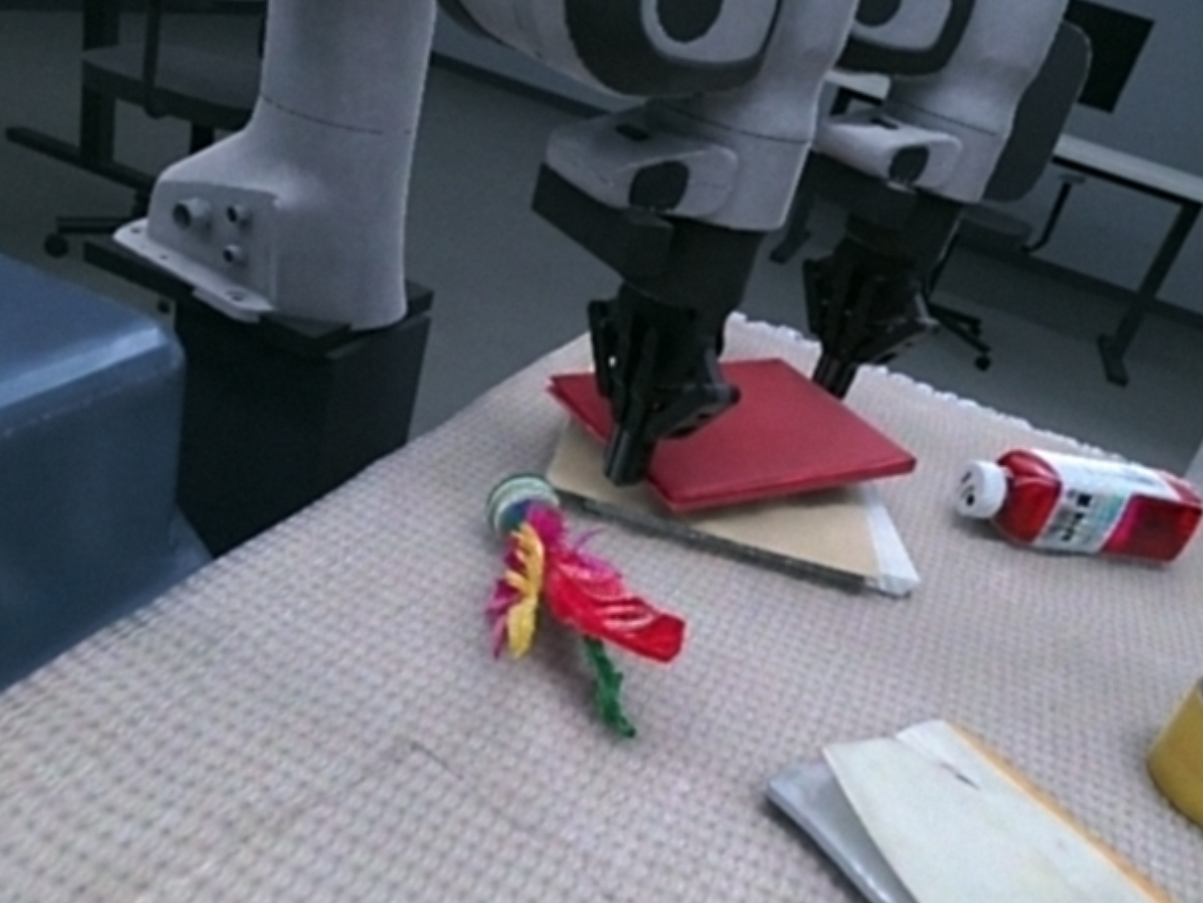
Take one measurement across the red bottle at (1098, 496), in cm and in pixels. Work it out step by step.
Real size: about 7.0 cm
Endpoints: (1089, 552), (1104, 461)
Size in the image = sqrt((1104 - 1089)^2 + (552 - 461)^2) = 92 px
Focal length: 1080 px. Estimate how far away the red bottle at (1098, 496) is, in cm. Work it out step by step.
Depth = focal length * real size / size in the image = 1080 * 7.0 / 92 = 82.2 cm
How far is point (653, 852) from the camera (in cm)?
44.3
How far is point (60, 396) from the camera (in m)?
0.600
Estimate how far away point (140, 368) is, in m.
0.655
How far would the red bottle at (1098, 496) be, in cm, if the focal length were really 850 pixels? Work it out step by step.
Depth = focal length * real size / size in the image = 850 * 7.0 / 92 = 64.7 cm
